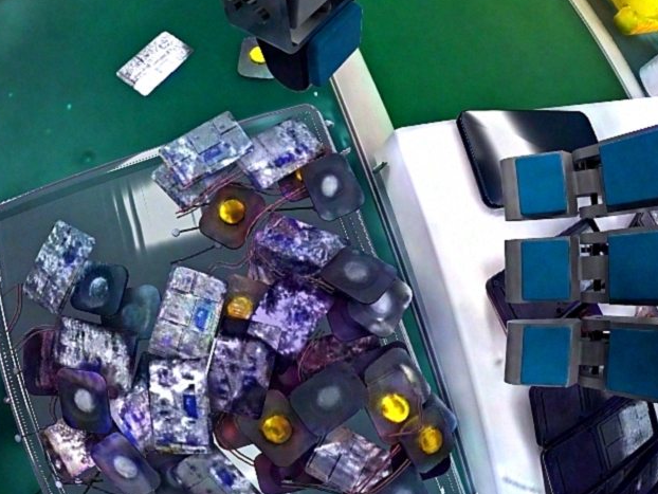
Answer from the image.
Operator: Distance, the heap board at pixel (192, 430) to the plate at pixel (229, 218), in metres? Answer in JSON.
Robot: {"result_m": 0.151}
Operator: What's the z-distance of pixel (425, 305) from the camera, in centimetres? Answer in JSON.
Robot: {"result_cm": 31.6}
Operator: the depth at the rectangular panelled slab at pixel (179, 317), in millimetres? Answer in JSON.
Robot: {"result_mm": 270}
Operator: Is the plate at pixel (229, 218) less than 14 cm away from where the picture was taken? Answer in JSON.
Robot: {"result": false}
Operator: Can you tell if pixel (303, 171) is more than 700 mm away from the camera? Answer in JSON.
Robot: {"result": false}
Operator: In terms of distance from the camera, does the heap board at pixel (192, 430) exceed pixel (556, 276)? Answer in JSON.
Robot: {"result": true}
